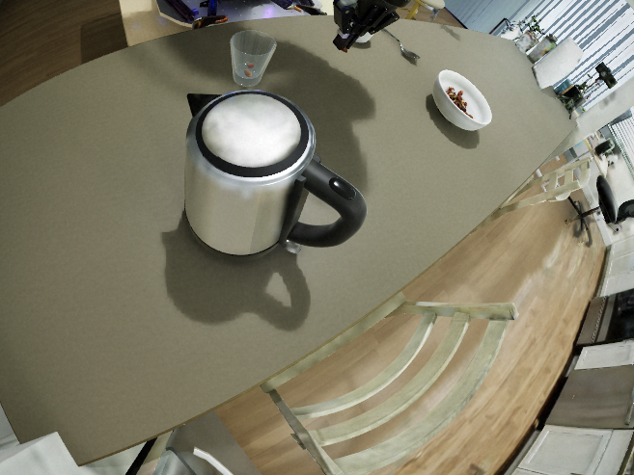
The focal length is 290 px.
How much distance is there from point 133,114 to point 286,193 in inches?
13.56

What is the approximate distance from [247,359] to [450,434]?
1631mm

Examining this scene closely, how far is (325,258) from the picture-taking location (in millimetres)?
402

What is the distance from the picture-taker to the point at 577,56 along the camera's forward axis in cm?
82.4

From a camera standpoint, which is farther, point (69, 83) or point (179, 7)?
point (179, 7)

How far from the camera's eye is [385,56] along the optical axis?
60.9cm

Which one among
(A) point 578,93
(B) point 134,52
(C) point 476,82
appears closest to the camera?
(B) point 134,52

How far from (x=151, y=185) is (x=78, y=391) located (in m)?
0.30

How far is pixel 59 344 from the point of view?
0.828 ft

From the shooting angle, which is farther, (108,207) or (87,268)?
(108,207)

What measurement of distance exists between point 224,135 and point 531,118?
1.13m

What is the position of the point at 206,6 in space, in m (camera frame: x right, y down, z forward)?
(-0.299, -0.615, 0.563)

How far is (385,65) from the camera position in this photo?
593 mm

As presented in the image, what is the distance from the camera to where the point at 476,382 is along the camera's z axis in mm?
410

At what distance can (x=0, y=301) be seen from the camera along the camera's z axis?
22.8 cm

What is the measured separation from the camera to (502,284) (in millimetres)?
1729

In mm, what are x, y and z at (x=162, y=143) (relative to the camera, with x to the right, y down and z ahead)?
(-231, -139, 376)
